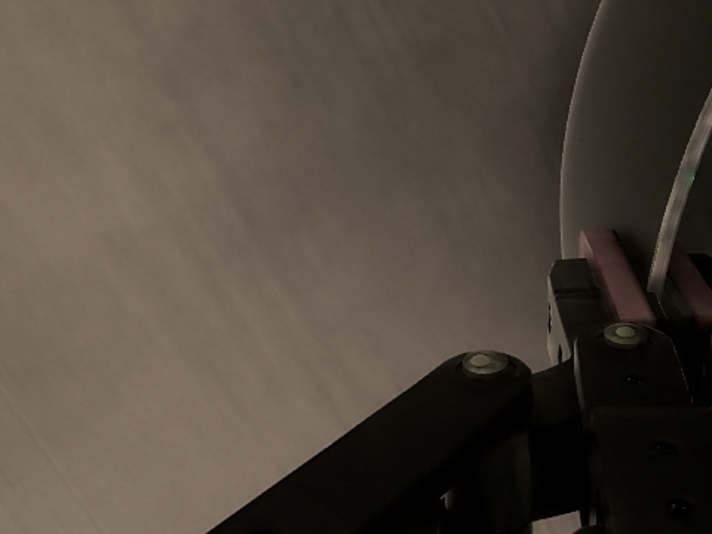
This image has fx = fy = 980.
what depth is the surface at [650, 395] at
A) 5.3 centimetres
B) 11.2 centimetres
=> B
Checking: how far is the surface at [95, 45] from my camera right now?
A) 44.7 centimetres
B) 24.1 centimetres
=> B
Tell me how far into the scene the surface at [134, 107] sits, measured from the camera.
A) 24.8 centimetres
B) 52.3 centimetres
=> A
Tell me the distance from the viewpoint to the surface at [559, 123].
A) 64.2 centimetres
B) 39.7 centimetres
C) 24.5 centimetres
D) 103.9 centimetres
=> C
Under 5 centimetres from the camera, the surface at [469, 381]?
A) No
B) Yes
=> A
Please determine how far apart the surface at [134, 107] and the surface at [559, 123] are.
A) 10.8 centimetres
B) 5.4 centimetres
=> A
